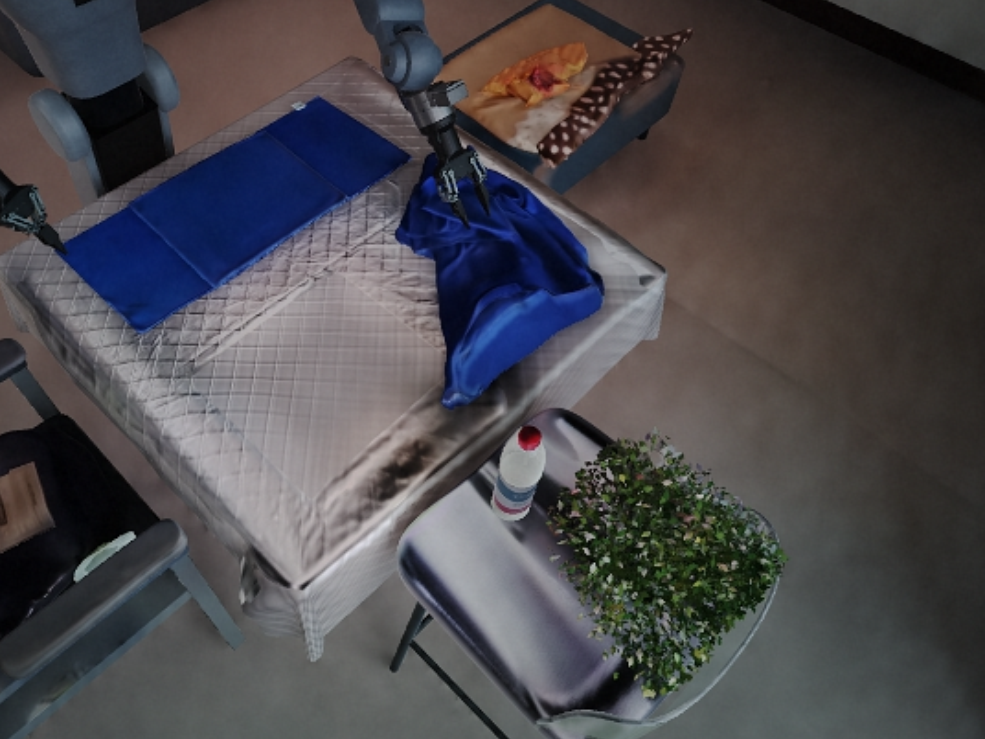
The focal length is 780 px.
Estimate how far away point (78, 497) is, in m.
1.44
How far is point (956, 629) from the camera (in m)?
1.89
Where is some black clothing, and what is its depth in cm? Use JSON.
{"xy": [28, 585], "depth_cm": 132.4}
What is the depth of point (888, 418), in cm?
221.6
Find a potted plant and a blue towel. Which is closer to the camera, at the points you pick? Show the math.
Potted plant: at (625, 574), depth ≈ 104.7 cm
Blue towel: at (127, 256), depth ≈ 151.4 cm
Comparison: 104.7 < 151.4
Closer: potted plant
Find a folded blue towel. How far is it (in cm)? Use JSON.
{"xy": [212, 221], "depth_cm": 155.3}
